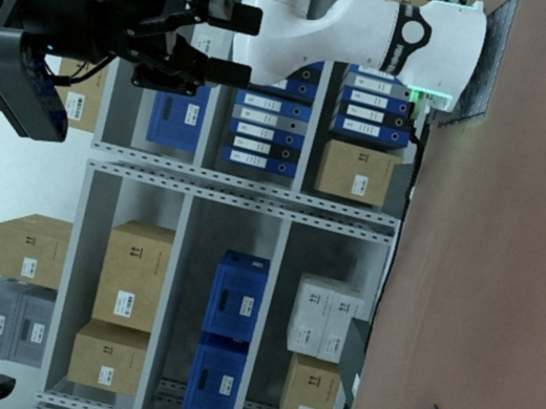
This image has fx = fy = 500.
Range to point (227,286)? 2112 mm
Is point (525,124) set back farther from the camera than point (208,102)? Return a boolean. false
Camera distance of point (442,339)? 694 mm
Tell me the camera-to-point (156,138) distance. 2081 mm
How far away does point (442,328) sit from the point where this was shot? 703 mm
